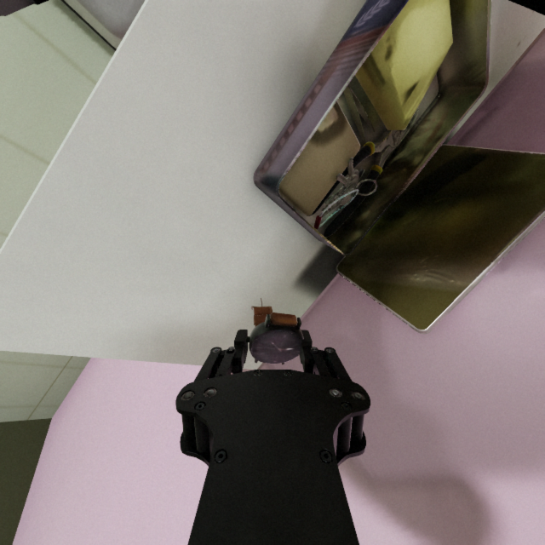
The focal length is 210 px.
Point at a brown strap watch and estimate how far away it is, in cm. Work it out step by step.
Location: (269, 341)
Edges: (252, 329), (303, 338)
Apparent size = sqrt((303 - 252)^2 + (338 - 329)^2) = 52 px
True size ≈ 3.8 cm
Depth = focal length * true size / apparent size = 210 * 3.8 / 52 = 15.3 cm
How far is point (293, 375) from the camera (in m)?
0.110
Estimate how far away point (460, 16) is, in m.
0.182
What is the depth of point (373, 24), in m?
0.150
